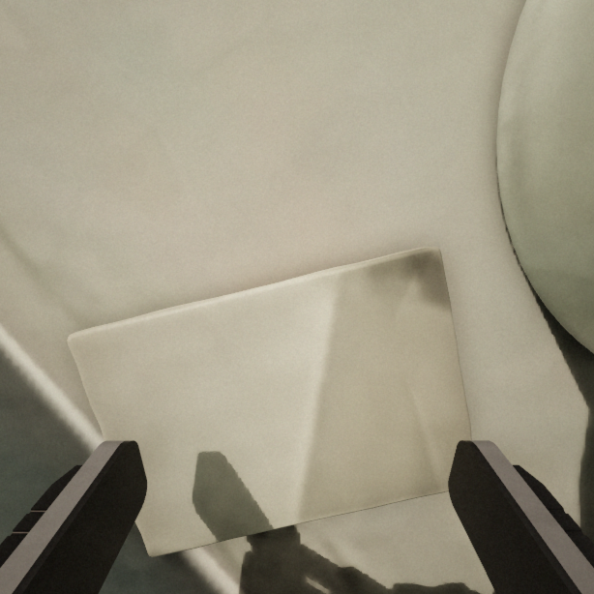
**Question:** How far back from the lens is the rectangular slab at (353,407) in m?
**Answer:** 0.099 m.

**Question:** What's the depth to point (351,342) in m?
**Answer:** 0.095 m.

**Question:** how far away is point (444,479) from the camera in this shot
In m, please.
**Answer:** 0.103 m.

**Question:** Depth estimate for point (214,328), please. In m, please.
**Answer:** 0.094 m.

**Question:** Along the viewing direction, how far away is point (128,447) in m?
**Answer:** 0.071 m.

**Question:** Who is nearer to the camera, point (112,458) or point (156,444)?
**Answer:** Point (112,458).

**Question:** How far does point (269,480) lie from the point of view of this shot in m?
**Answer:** 0.102 m.

